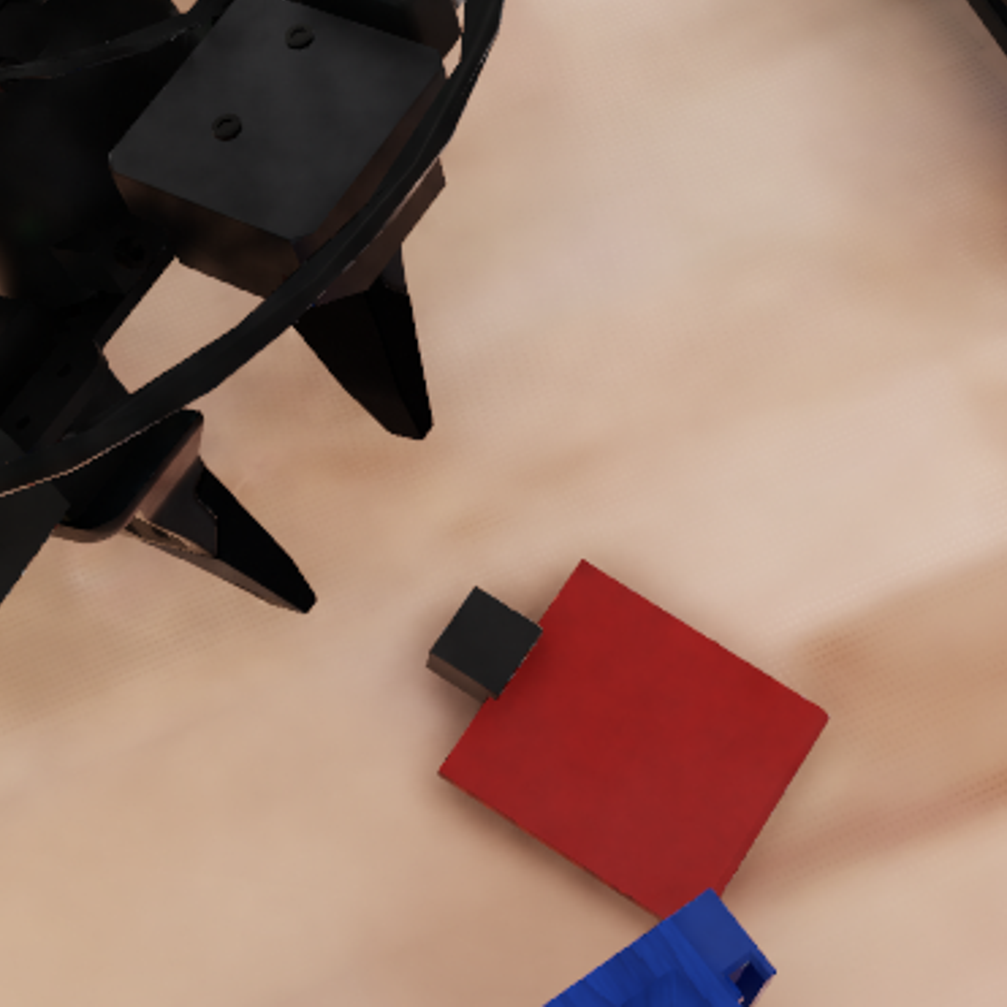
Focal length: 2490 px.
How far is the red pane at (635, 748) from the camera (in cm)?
50.6
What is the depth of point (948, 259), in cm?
56.7
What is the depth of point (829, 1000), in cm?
49.3
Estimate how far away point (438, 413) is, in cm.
55.1
